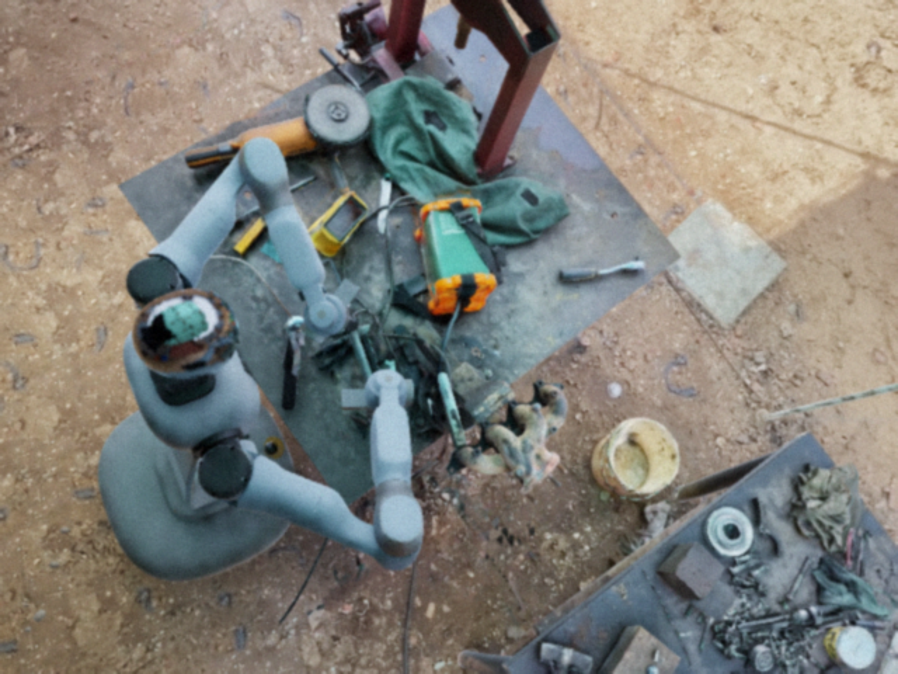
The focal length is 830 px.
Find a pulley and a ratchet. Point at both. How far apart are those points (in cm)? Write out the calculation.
Pulley: at (731, 523), depth ≈ 212.5 cm
Ratchet: at (578, 271), depth ≈ 230.9 cm
Gap across the image ≈ 75.0 cm
Depth gap = 230.9 − 212.5 = 18.4 cm
Total distance = √(gap across the image² + depth gap²) = √(75.0² + 18.4²) = 77.2 cm
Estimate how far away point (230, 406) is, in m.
1.58
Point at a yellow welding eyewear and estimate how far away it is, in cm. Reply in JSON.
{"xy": [334, 219], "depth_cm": 218.4}
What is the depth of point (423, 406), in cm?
211.0
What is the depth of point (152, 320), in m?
1.34
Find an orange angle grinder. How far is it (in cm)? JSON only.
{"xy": [334, 104], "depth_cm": 224.4}
